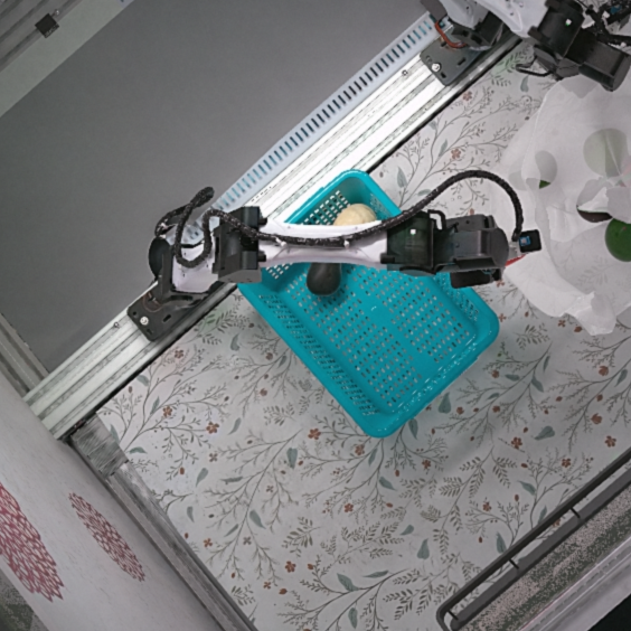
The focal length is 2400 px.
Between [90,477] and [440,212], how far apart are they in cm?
79.9

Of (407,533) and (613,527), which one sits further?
(407,533)

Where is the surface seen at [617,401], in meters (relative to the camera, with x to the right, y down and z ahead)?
(0.458, 0.130, 3.654)

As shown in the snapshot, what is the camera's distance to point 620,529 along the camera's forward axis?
8.735 feet

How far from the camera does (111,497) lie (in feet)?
12.532

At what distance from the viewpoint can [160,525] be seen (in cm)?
377.7

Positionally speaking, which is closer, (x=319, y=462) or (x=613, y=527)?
(x=613, y=527)

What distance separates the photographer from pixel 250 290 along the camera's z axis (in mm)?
3669

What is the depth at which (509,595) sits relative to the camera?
2675 millimetres

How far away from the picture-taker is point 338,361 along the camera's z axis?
373.2 centimetres

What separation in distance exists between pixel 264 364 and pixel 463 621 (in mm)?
630

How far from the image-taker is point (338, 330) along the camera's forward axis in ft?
12.290

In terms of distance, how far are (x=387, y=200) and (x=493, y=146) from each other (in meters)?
0.211

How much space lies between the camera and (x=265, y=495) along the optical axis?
3.733 meters

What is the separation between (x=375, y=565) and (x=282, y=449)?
23.2 centimetres

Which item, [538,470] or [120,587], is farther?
[538,470]

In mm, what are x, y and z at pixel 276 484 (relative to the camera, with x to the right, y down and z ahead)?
(-60, 263, 3732)

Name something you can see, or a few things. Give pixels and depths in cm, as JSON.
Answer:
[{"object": "turquoise plastic basket", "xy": [478, 335], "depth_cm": 369.2}]
